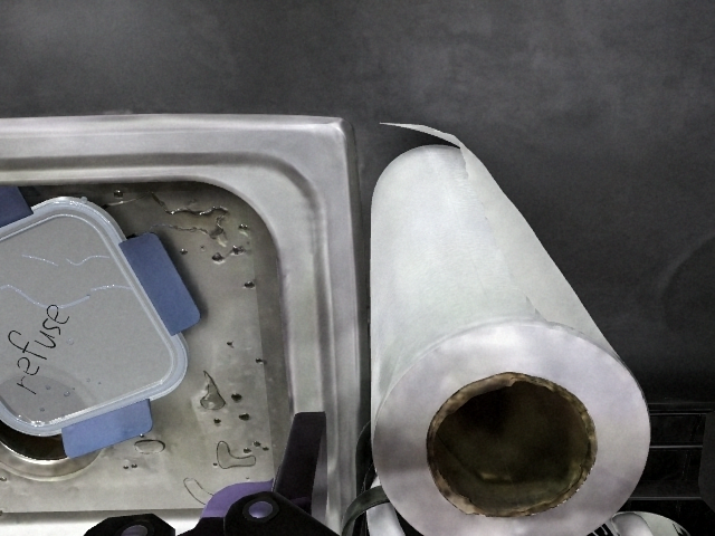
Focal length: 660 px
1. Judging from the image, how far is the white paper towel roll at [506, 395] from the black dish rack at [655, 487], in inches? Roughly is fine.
roughly 4 in
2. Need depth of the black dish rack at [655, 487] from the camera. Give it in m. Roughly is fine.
Its depth is about 0.26 m.
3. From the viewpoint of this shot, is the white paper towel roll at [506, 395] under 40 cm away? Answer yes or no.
yes
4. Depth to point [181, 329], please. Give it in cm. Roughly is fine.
Depth: 50 cm.
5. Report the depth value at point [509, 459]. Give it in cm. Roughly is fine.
Estimated at 18 cm.
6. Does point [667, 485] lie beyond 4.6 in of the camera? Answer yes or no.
yes
